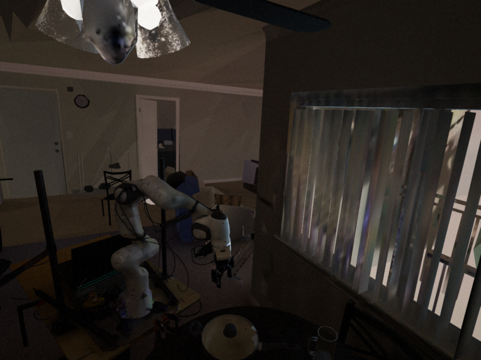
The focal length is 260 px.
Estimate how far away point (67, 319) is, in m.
1.32
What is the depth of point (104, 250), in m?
1.56
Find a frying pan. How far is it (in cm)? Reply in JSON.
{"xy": [262, 346], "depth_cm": 121.2}
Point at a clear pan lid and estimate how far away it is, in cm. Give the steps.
Pixel: (236, 335)
Endpoints: (201, 337), (258, 337)
Span in the image = 258 - 201 = 57 px
Real span ~ 26.5 cm
Distance = focal length * real span / span in the image = 260 * 26.5 / 57 = 120.9 cm
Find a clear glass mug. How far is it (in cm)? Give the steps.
Pixel: (325, 344)
Endpoints: (306, 343), (336, 343)
Span in the image = 336 - 306 = 30 px
Real span ~ 12.7 cm
Distance = focal length * real span / span in the image = 260 * 12.7 / 30 = 110.1 cm
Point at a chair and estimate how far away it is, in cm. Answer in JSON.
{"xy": [346, 319], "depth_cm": 142.4}
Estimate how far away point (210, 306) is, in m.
2.57
